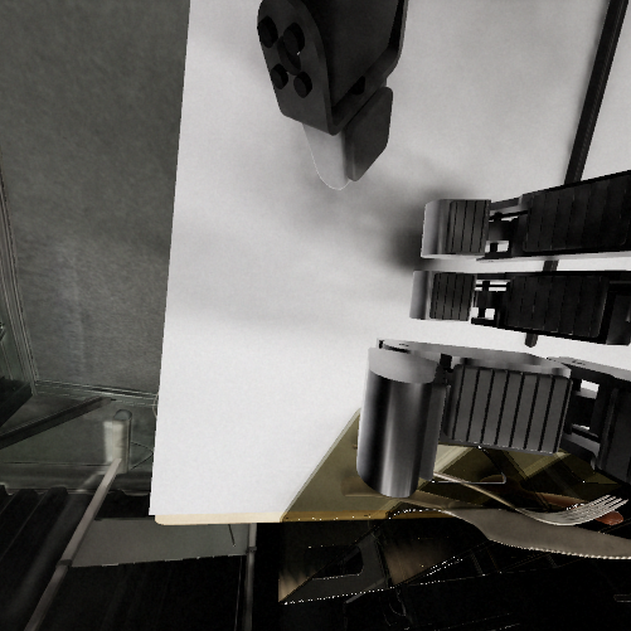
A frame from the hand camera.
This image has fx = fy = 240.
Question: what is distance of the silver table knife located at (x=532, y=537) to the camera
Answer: 17.8 cm

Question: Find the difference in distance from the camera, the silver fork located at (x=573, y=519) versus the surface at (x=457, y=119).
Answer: 7.2 cm

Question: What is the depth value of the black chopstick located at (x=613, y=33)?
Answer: 9.0 cm

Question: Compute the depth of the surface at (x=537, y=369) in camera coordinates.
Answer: 6.3 cm

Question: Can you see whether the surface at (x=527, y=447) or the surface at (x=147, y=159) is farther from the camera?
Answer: The surface at (x=147, y=159)

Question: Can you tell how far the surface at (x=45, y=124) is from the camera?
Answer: 52.2 cm

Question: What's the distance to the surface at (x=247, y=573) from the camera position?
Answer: 102.3 cm

